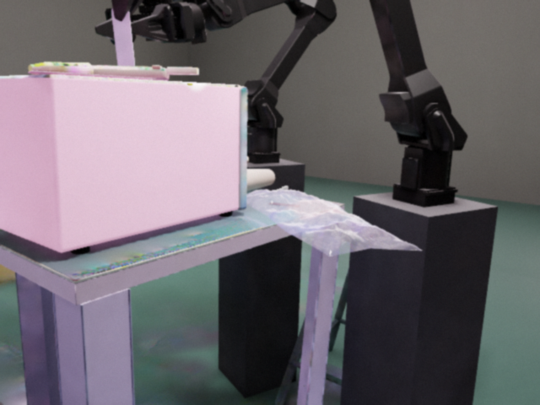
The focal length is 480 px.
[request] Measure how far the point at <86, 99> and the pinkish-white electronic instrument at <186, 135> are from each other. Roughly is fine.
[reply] 11 cm
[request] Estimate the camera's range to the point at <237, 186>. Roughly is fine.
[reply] 56 cm
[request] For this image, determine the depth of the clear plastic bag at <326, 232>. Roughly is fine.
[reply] 46 cm
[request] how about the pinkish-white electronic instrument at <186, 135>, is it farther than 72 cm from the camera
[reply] No
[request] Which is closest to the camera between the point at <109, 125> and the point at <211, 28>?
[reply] The point at <109, 125>
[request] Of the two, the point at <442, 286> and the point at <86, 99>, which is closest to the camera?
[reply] The point at <86, 99>
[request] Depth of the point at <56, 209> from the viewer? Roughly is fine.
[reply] 39 cm
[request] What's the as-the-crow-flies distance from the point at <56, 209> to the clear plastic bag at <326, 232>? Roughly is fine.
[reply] 24 cm
